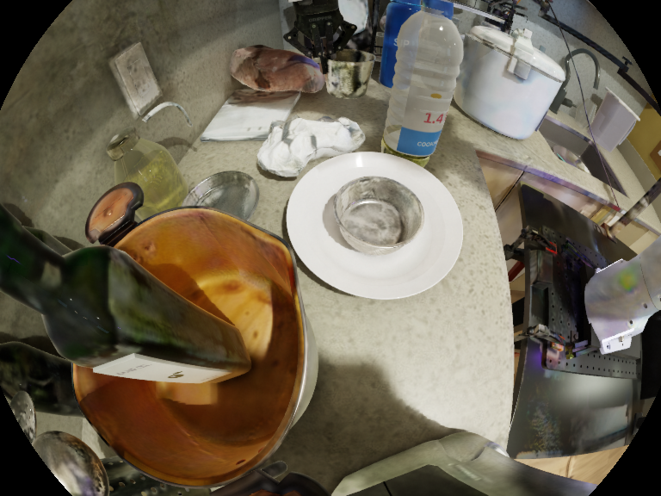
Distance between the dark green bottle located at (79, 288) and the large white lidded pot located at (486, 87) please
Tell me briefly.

I get 0.682 m.

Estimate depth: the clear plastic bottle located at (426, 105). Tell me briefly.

About 0.274 m.

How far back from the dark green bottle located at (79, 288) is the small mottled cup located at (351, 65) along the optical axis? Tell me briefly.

Around 0.281 m deeper.

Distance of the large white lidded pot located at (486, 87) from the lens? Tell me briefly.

I'd estimate 0.396 m.

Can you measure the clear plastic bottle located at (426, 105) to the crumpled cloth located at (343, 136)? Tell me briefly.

About 0.143 m, straight-line.

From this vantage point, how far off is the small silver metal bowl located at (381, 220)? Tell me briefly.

0.335 m, roughly.

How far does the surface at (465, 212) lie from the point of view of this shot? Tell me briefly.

Roughly 0.351 m.

